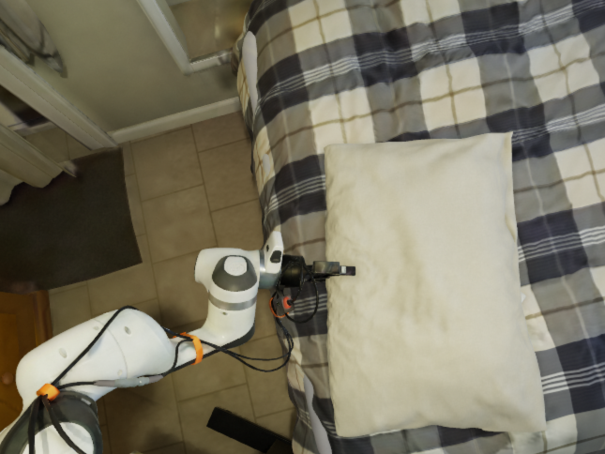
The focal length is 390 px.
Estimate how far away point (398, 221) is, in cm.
90.1
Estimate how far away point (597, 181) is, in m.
0.987
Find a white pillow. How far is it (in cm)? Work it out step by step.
Position in the image: (445, 338)
Edges: (420, 139), (439, 425)
Size in the image = sqrt((439 - 420)^2 + (425 - 139)^2) = 287 px
Physical size ≈ 66.3 cm
Depth = focal length * physical size / size in the image = 390 * 66.3 / 287 = 90.1 cm
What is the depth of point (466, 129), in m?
1.036
